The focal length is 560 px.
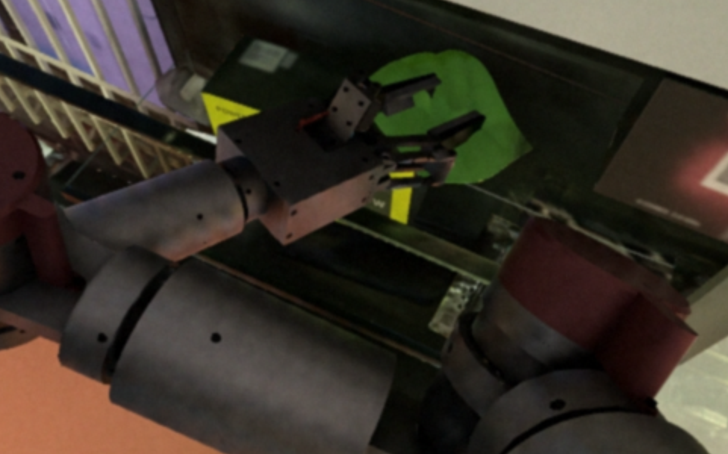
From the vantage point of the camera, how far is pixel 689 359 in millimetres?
351

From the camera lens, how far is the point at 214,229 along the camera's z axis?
0.338 meters

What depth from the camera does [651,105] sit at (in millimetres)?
389

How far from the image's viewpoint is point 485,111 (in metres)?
0.492

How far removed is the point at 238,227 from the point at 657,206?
0.342 m

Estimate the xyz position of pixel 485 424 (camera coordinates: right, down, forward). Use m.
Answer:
(0.042, 0.069, 0.192)

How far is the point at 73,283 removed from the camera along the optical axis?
0.836ft

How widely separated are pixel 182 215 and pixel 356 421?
16.1cm

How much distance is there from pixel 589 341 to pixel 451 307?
1.629ft

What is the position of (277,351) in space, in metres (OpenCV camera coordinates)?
(-0.036, 0.052, 0.235)

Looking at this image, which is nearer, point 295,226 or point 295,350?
point 295,350

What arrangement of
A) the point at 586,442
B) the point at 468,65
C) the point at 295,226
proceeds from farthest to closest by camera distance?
1. the point at 468,65
2. the point at 295,226
3. the point at 586,442

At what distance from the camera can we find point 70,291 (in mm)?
255

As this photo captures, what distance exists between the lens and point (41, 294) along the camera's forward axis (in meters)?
0.251

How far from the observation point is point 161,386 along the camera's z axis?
0.229 meters

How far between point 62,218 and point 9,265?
0.145 ft

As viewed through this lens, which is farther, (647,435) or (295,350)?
(295,350)

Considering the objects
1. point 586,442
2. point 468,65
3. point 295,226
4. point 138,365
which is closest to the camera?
point 586,442

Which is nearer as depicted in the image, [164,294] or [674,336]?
[674,336]

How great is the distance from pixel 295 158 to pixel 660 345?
257mm

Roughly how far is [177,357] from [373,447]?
0.089 metres

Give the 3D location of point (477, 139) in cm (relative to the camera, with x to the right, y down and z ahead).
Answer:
(9.6, -7.4, 47.4)

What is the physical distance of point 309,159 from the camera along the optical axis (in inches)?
14.76
